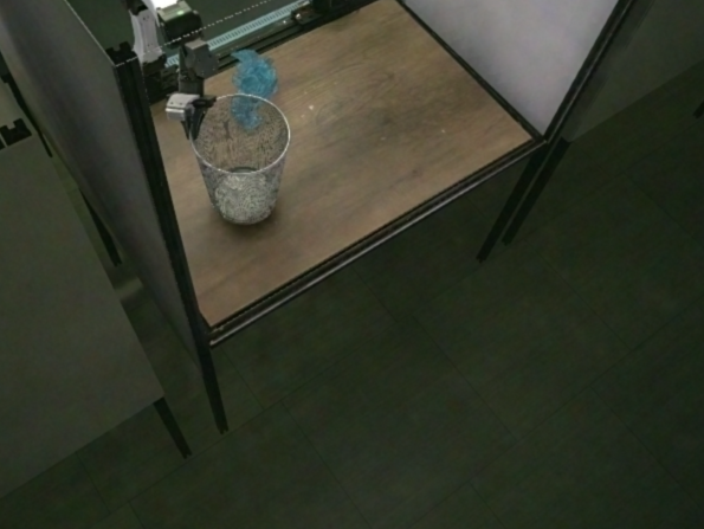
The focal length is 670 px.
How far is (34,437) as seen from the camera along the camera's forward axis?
4.519 feet

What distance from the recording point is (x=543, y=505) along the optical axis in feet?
7.46

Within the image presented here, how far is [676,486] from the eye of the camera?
2350mm

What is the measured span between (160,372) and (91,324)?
1.23m

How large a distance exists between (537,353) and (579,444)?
356mm

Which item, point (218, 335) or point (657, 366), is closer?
point (218, 335)

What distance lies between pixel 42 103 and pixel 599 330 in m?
2.07

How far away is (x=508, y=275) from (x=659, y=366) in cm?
64.9

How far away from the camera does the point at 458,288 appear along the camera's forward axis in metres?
2.65

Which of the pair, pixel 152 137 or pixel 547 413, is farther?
pixel 547 413

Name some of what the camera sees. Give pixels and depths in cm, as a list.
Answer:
- grey mesh trash bin (231, 188): 159.7 cm
- blue trash bag (253, 70): 194.4 cm

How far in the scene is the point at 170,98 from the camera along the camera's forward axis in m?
1.49

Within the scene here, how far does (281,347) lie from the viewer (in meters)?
2.45

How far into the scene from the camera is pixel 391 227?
6.090 ft

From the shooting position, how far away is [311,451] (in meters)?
2.28

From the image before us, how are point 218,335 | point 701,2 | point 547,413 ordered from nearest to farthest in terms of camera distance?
point 218,335
point 701,2
point 547,413

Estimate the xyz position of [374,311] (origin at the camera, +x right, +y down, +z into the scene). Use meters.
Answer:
(0.085, 0.181, 2.560)

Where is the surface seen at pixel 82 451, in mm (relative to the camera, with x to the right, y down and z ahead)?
(-907, 629, 2201)
